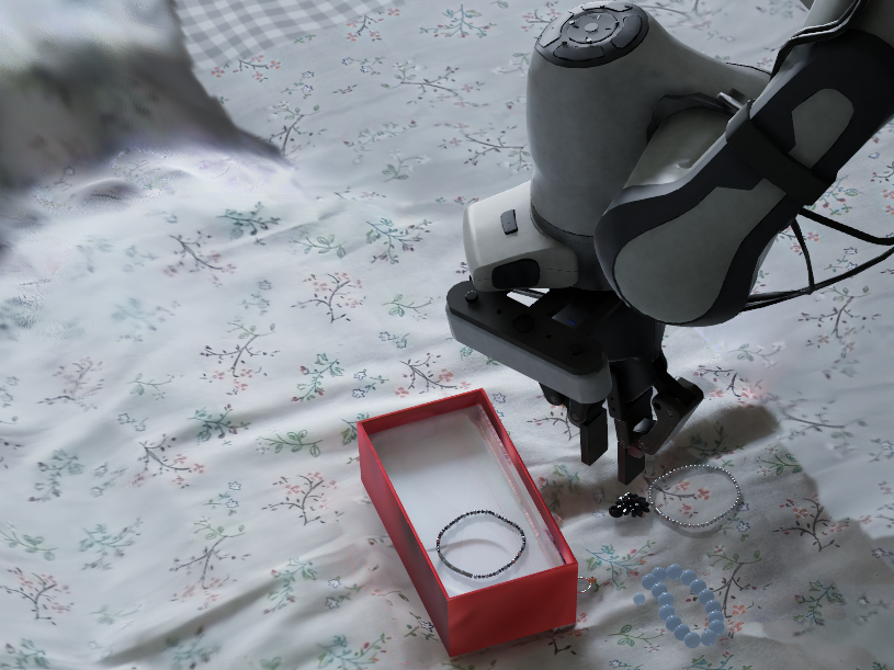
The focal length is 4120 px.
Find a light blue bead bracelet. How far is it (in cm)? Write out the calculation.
Location: (660, 591)
Edges: (662, 620), (708, 590)
Apparent size = √((708 − 662)² + (620 − 590)²) = 55 px
Actual size ≈ 3.8 cm
Distance from the camera = focal length × actual size / apparent size = 4120 × 3.8 / 55 = 284.7 cm
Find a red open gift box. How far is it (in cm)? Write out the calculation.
Location: (452, 477)
Edges: (399, 555), (536, 486)
Apparent size = √((536 − 399)² + (555 − 486)²) = 153 px
Actual size ≈ 10.6 cm
Distance from the camera = focal length × actual size / apparent size = 4120 × 10.6 / 153 = 285.4 cm
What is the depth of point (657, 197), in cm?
241.9
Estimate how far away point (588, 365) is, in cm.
255.5
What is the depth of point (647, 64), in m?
2.478
